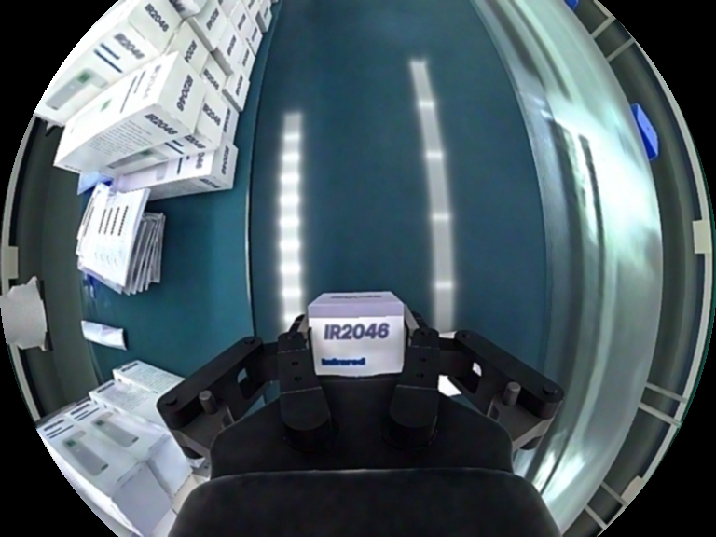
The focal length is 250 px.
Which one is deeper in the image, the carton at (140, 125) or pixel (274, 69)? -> pixel (274, 69)
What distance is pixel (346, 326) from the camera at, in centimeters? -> 12.0
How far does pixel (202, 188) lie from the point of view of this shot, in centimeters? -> 21.8
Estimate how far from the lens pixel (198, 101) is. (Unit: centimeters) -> 12.8
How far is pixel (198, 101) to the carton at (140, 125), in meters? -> 0.047
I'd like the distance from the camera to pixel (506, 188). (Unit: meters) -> 0.240
